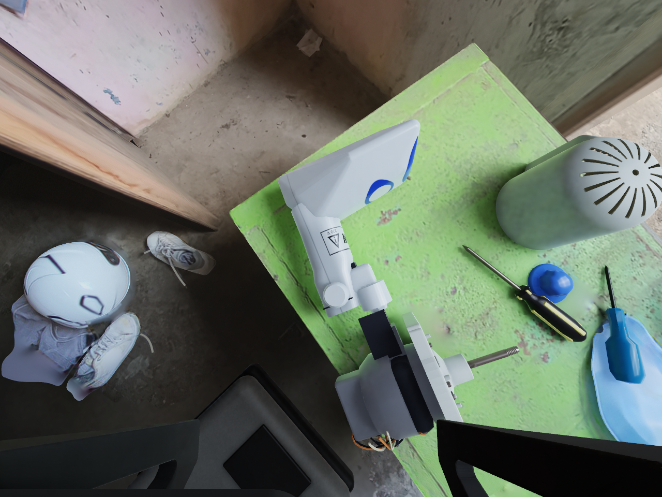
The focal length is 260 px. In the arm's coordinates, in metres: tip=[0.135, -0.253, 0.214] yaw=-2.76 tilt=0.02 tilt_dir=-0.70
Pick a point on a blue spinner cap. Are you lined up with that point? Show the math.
Blue spinner cap: pixel (551, 277)
Spot straight below the gripper: (329, 329)
Offset right in the picture ≈ 0.298 m
Offset up in the picture ≈ 0.069 m
Picture right, in the arm's axes = (cos(yaw), sin(yaw)) = (cos(-2.76), sin(-2.76)) = (-0.928, -0.372)
Picture up, in the arm's axes = (-sin(yaw), cos(yaw)) = (0.372, -0.928)
Move = offset right · picture right + offset up · picture up = 0.298 · (-0.928, -0.372) + 0.069 · (0.372, -0.928) = (-0.251, -0.175) m
Target = tip + move = (0.135, -0.253) + (-0.251, -0.175) = (-0.116, -0.428) m
Distance to move = √((-0.251)² + (-0.175)²) = 0.306 m
Lined up (within 0.02 m)? 0.306 ≥ 0.02, so no
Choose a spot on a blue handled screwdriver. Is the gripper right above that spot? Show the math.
Blue handled screwdriver: pixel (628, 370)
Spot straight below the gripper: (329, 329)
Offset right in the picture ≈ 0.369 m
Offset up in the picture ≈ -0.045 m
Picture right, in the arm's axes = (cos(yaw), sin(yaw)) = (cos(-2.76), sin(-2.76)) = (-0.928, -0.372)
Picture up, in the arm's axes = (-sin(yaw), cos(yaw)) = (0.372, -0.928)
Move = offset right · picture right + offset up · picture up = 0.369 · (-0.928, -0.372) + (-0.045) · (0.372, -0.928) = (-0.359, -0.096) m
Target = tip + move = (0.135, -0.253) + (-0.359, -0.096) = (-0.224, -0.349) m
Distance to move = √((-0.359)² + (-0.096)²) = 0.372 m
Lined up (within 0.02 m)? 0.372 ≥ 0.02, so no
